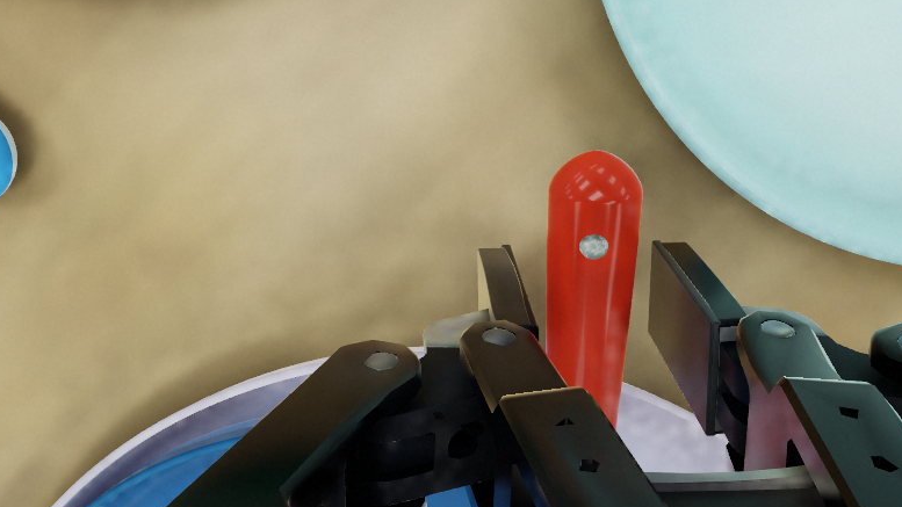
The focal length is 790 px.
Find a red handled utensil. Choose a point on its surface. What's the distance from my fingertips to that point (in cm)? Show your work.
Where the fingertips would meet: at (577, 287), depth: about 16.9 cm
Red handled utensil: at (604, 214), depth: about 14.6 cm
Ahead = object depth - fingertip depth = 14.6 - 16.9 = -2.3 cm
Right of the fingertips: about 0.0 cm
Down from the fingertips: about -1.8 cm
Distance = sqrt(ahead^2 + right^2 + down^2) = sqrt((-2.3)^2 + 0.0^2 + (-1.8)^2) = 2.9 cm
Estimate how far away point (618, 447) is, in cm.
8.8
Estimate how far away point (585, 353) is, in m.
0.158
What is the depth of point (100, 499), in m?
0.185
